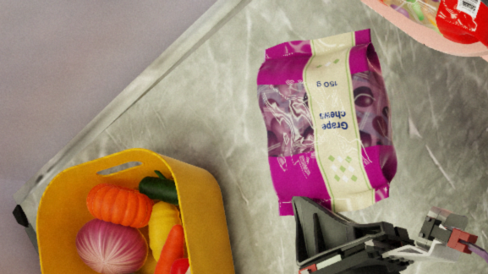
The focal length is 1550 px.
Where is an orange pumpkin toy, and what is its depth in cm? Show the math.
Pixel: (124, 204)
Edges: (87, 197), (151, 212)
Apparent size = sqrt((151 - 87)**2 + (212 - 197)**2) = 66 px
True size ~ 7.9 cm
Distance = focal length * true size / apparent size = 1550 * 7.9 / 66 = 185.5 cm
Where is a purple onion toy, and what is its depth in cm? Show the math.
Pixel: (112, 253)
Edges: (75, 240), (146, 257)
Apparent size = sqrt((146 - 75)**2 + (257 - 240)**2) = 73 px
True size ~ 9.0 cm
Distance = focal length * true size / apparent size = 1550 * 9.0 / 73 = 191.1 cm
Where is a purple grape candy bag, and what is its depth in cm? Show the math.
Pixel: (345, 148)
Edges: (313, 39), (342, 212)
Apparent size = sqrt((342 - 313)**2 + (212 - 39)**2) = 175 px
True size ~ 17.3 cm
Distance = focal length * true size / apparent size = 1550 * 17.3 / 175 = 153.2 cm
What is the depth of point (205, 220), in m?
1.810
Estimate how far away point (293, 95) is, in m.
1.521
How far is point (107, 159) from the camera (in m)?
1.829
